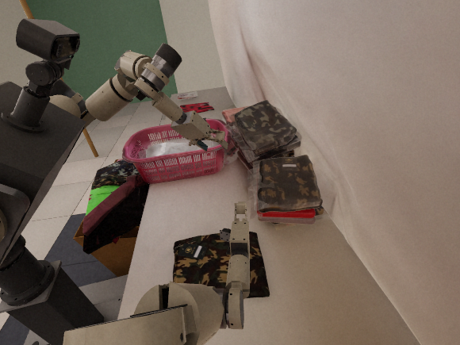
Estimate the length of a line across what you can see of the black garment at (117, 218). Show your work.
Real size: about 11.9 cm
Opposite edges: (110, 210), (129, 231)
Apparent size = sqrt((129 - 110)^2 + (231 - 210)^2) = 28 px
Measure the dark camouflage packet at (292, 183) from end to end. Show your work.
Real size: about 21.9 cm
Opposite edges: (253, 187), (317, 181)
Apparent size = sqrt((317 - 253)^2 + (187 - 181)^2) = 64 px
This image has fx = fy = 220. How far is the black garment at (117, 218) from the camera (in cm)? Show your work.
Depth = focal length * real size / apparent size = 220 * 11.9 / 28 = 93.5 cm
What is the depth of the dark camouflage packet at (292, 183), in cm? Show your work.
Depth = focal length * real size / apparent size = 220 * 21.9 / 64 = 75.3 cm
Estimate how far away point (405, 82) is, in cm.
24.4
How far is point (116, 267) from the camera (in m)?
1.320
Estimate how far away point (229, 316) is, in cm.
33.8
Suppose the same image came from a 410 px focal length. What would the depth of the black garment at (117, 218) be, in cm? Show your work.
Depth = focal length * real size / apparent size = 410 * 11.9 / 28 = 174.2 cm
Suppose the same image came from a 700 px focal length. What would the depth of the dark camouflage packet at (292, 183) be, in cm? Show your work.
Depth = focal length * real size / apparent size = 700 * 21.9 / 64 = 239.5 cm
